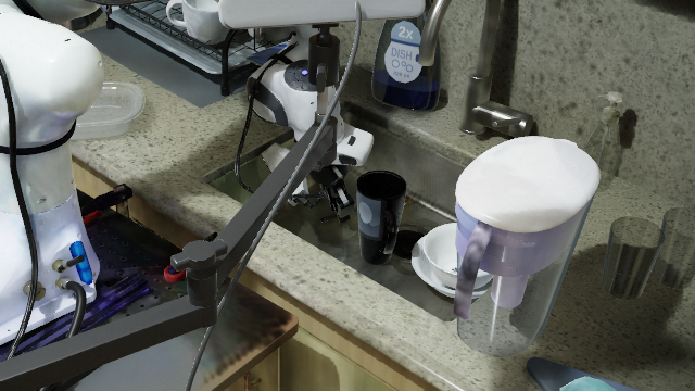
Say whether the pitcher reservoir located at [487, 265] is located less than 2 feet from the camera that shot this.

no

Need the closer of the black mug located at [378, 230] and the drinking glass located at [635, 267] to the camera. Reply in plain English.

It's the drinking glass.

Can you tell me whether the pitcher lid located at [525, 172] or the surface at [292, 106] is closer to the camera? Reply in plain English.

The pitcher lid located at [525, 172] sits closer.

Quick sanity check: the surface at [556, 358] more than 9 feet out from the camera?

no

